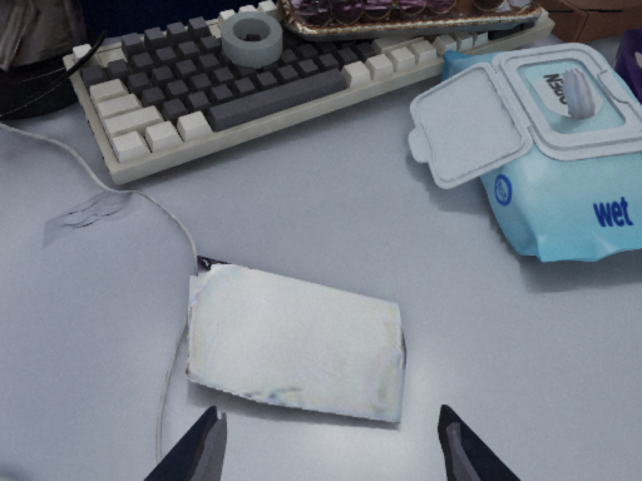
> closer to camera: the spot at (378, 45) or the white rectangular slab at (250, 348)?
the white rectangular slab at (250, 348)
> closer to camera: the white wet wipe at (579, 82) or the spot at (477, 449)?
the spot at (477, 449)
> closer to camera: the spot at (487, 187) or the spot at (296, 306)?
the spot at (296, 306)
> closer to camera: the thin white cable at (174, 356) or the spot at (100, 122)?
the thin white cable at (174, 356)
